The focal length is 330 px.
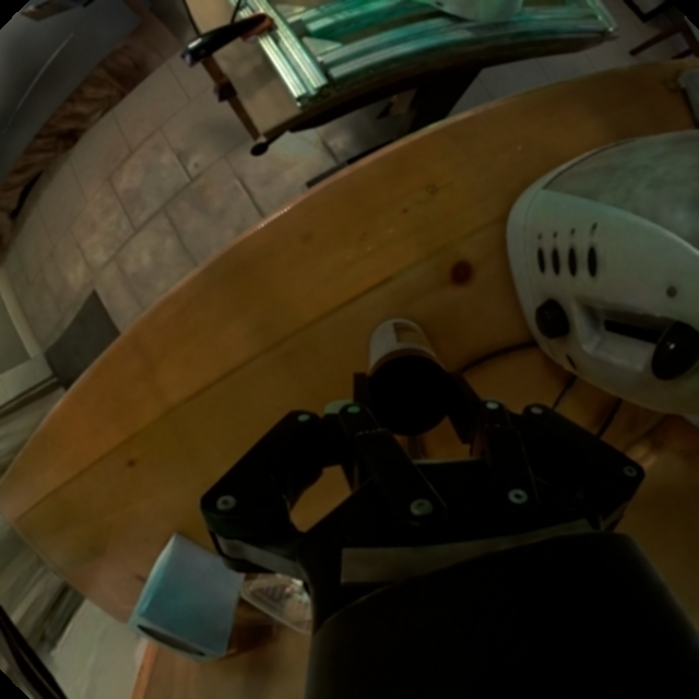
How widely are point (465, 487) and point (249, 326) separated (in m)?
0.202

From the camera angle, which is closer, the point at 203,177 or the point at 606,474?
the point at 606,474

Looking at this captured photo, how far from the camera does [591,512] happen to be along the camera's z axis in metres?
0.063

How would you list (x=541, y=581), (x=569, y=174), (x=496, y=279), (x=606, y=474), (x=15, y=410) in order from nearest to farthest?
(x=541, y=581) < (x=606, y=474) < (x=569, y=174) < (x=496, y=279) < (x=15, y=410)

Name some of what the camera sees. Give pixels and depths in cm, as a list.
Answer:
- blue tissue box (192, 576): 29.6 cm
- power cord (496, 354): 23.8 cm

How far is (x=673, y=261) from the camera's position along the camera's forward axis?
0.248 feet

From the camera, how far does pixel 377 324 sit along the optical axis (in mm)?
241

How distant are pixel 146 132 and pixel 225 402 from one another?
4.346 ft

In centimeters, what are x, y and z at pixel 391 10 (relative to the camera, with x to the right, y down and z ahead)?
(4.8, -38.9, 22.7)

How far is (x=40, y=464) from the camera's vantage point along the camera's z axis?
0.314 metres

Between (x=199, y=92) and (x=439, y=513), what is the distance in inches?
56.24

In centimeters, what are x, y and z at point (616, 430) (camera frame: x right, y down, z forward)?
(30.3, 9.2, 27.5)

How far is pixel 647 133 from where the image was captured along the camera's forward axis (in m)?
0.171

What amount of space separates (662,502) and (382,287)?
0.364m

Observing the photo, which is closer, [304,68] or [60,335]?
[304,68]

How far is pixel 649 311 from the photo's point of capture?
93 millimetres

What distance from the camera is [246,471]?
0.281ft

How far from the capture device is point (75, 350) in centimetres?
122.4
